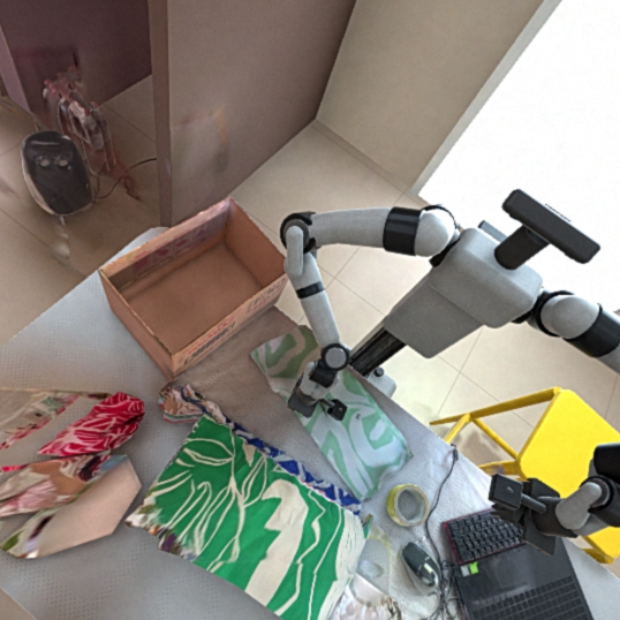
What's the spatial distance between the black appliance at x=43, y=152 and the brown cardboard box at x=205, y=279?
approx. 1.17 m
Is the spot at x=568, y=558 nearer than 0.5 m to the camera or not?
nope
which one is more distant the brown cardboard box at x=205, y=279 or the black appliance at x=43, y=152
the black appliance
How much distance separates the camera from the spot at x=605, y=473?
approx. 0.64 m
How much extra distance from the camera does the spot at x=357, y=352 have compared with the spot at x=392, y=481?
approx. 0.48 m
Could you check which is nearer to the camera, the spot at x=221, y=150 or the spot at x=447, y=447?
the spot at x=447, y=447
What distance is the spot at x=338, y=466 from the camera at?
approx. 1.15 m
